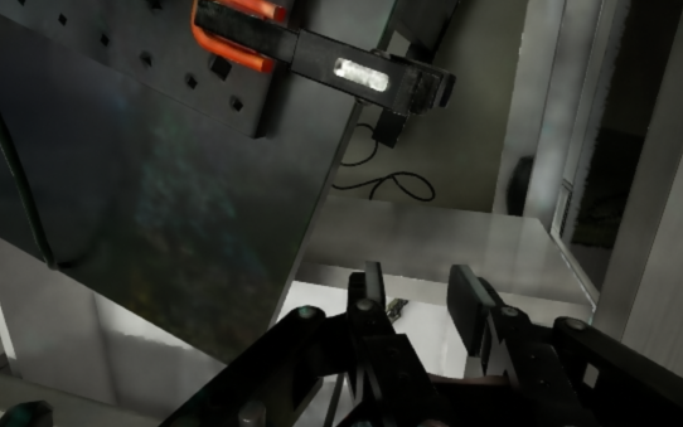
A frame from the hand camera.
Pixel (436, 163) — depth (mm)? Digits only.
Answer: 1090
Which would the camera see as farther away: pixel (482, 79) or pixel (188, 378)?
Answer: pixel (482, 79)
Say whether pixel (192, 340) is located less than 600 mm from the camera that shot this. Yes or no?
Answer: Yes.
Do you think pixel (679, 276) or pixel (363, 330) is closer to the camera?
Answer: pixel (363, 330)
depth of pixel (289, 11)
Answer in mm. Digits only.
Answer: 162
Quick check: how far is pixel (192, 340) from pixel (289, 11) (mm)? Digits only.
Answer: 213
